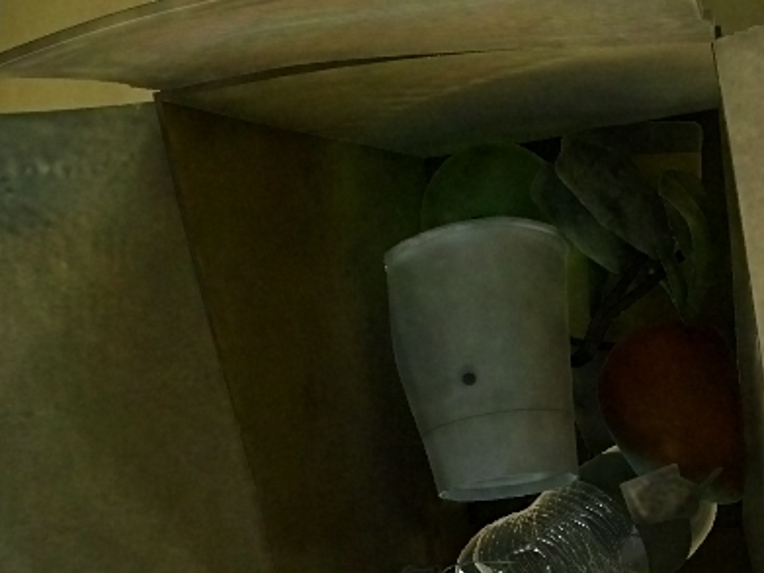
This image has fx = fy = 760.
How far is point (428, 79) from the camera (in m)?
0.228
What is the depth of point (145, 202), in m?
0.232
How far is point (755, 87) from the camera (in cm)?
17.5
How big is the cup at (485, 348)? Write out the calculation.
Real span: about 12.6 cm
Opposite edges: (473, 219), (500, 498)
Span in the image = sqrt((500 - 473)^2 + (498 - 219)^2) = 280 px
